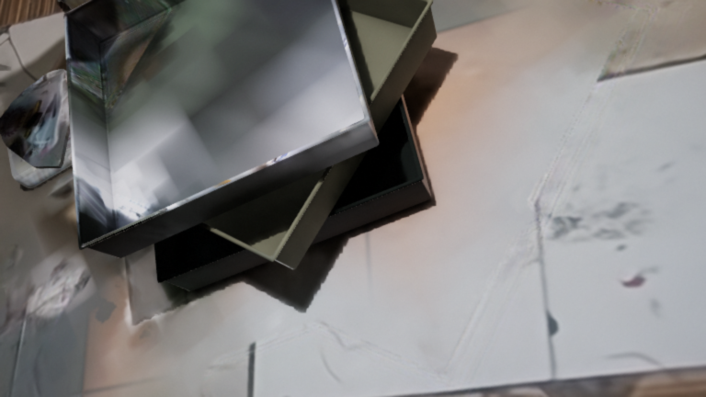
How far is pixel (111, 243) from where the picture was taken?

121 cm

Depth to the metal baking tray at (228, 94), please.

130 cm

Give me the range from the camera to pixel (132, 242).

122 cm

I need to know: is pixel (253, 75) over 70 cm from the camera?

Yes

